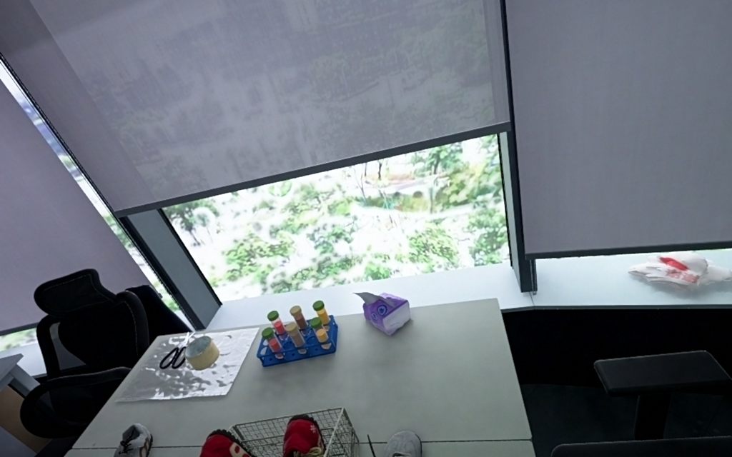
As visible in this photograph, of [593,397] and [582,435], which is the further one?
[593,397]

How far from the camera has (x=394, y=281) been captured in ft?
5.612

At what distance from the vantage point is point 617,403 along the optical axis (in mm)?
1450

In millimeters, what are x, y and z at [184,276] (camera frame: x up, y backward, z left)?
(-227, -1728, 853)

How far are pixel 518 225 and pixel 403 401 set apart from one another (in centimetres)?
74.1

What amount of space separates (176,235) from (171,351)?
666 millimetres

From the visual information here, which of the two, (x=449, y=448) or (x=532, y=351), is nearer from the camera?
(x=449, y=448)

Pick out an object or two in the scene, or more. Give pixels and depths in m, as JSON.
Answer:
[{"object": "purple tissue pack", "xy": [389, 311], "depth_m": 1.028}, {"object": "wire basket", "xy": [351, 431], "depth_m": 0.767}, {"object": "beige tape roll", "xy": [199, 358], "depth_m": 1.102}]

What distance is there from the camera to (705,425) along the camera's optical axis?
1308mm

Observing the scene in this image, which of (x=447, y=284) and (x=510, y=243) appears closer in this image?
(x=510, y=243)

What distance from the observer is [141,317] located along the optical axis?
1.362 m

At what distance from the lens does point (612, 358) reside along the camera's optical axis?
1414 mm

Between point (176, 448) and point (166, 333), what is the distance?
2.410ft

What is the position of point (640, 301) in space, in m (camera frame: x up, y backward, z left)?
(-0.250, -1.254, -0.939)

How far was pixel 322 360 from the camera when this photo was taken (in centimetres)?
103.0

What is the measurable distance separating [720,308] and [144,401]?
5.963ft

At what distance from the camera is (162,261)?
1.618 meters

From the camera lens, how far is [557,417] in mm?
1467
